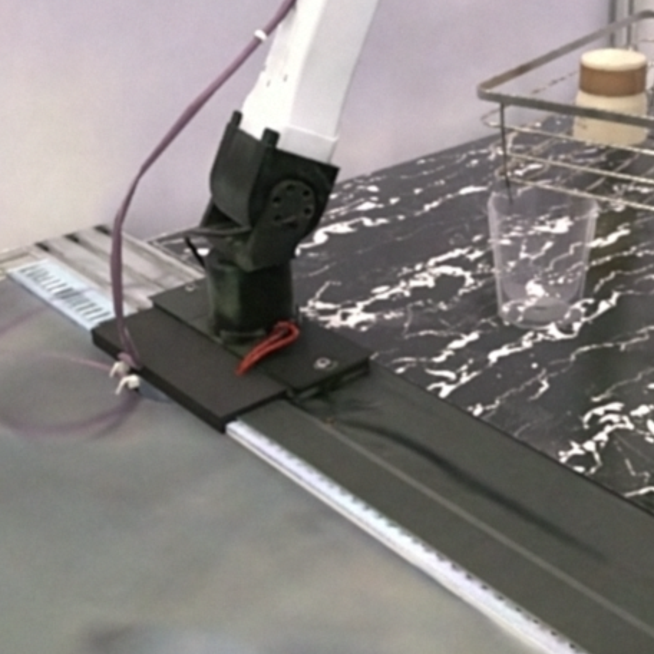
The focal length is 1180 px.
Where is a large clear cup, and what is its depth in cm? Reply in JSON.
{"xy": [529, 244], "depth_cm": 87.0}
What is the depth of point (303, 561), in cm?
66.2
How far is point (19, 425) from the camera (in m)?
0.80
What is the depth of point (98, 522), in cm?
69.7
